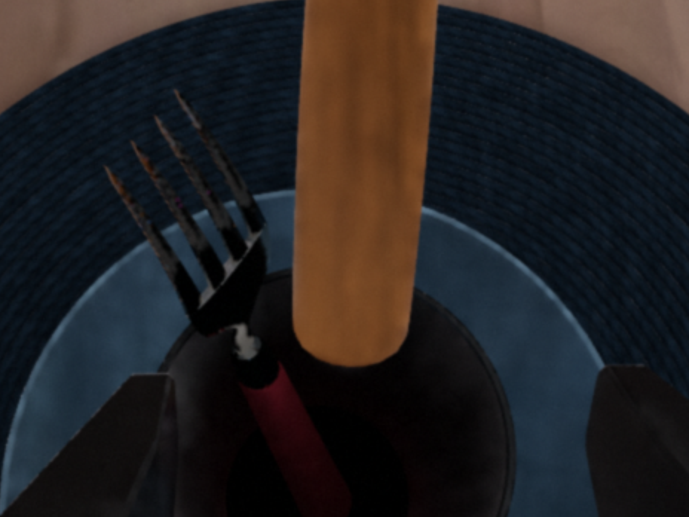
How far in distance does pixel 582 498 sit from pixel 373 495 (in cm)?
6.5

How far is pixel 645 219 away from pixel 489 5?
10.3 cm

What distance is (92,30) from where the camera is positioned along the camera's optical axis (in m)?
0.39

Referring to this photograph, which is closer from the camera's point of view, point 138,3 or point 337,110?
point 337,110

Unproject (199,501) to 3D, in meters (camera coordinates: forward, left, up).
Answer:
(0.264, 0.037, -0.062)

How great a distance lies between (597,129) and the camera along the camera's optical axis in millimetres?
385

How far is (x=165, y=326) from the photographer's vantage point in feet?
1.08

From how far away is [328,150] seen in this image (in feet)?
0.38

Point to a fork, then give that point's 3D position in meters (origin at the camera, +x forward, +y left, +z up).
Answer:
[285,424], at (0.260, 0.015, -0.041)

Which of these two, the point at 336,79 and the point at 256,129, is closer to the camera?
the point at 336,79

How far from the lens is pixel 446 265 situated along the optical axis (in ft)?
1.05

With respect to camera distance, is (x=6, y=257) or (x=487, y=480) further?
(x=6, y=257)

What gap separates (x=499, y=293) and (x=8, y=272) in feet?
0.56

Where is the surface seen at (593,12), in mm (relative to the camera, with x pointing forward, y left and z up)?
(405, -96, 95)

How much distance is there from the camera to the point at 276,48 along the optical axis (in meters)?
0.39

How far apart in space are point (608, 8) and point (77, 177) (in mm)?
213

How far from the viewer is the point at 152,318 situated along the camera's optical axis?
0.32 metres

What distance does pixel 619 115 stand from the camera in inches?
15.28
